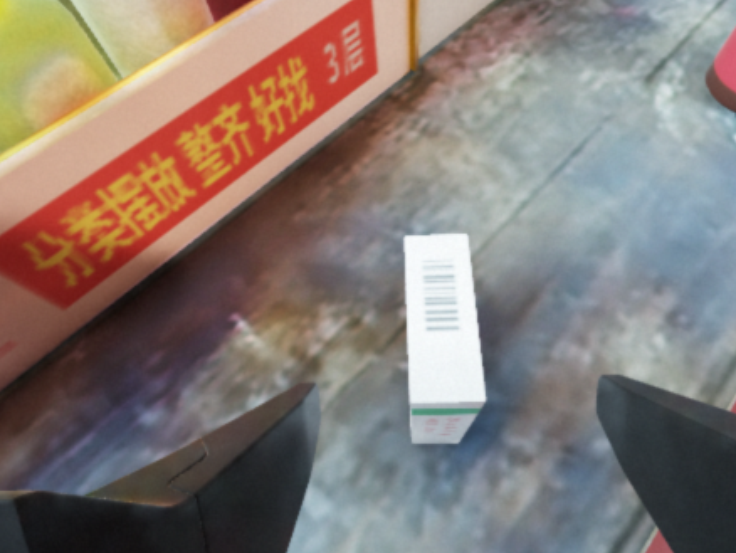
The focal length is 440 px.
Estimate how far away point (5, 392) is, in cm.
20.8
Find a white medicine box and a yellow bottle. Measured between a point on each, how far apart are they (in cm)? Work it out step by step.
White medicine box: at (444, 330), depth ≈ 12.2 cm
Yellow bottle: at (12, 41), depth ≈ 14.2 cm
Difference across the image ≈ 16.6 cm
Depth difference = 14.2 − 12.2 = 2.0 cm
Total distance = √(difference across the image² + depth difference²) = √(16.6² + 2.0²) = 16.7 cm
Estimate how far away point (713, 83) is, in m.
0.26
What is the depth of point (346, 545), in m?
0.17
